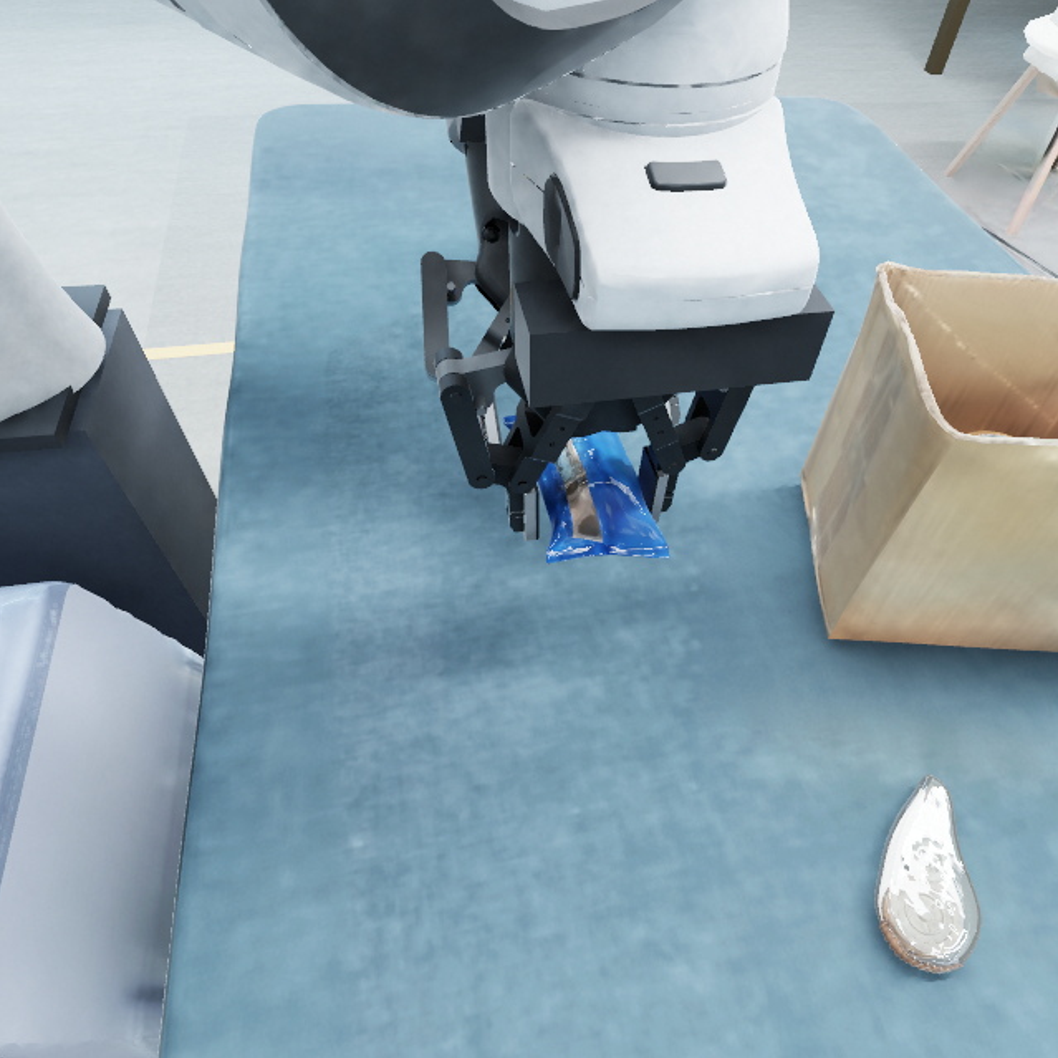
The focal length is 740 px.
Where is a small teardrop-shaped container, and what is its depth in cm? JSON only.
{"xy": [921, 853], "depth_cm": 33.9}
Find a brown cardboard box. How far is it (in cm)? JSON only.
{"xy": [1052, 529], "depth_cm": 34.7}
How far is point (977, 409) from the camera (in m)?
0.453
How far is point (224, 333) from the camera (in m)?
1.728
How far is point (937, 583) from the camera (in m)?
0.382
